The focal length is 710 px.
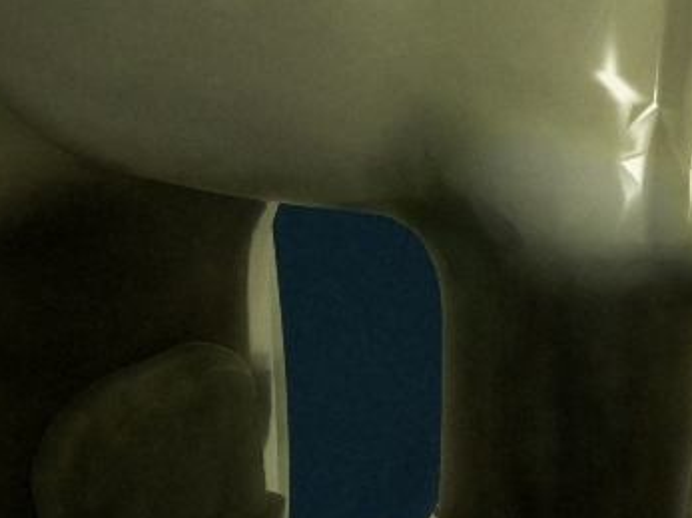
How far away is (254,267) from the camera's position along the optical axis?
134mm

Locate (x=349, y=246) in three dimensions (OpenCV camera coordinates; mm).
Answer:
(3, -3, 239)

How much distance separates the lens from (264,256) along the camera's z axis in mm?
143

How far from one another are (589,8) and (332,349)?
197 millimetres

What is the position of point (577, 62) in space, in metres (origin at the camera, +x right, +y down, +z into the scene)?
(0.015, -0.013, 0.048)

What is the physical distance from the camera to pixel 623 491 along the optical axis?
2.28 inches

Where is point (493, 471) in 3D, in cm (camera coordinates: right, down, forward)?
(1.3, 1.9, 6.1)

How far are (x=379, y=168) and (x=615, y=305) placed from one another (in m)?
0.021

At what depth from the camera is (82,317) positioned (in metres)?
0.097

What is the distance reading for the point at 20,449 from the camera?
0.313 ft

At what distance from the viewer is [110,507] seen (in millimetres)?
96

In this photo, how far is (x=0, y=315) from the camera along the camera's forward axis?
8.9cm

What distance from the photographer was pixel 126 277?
0.099 metres

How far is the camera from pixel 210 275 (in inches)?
4.56
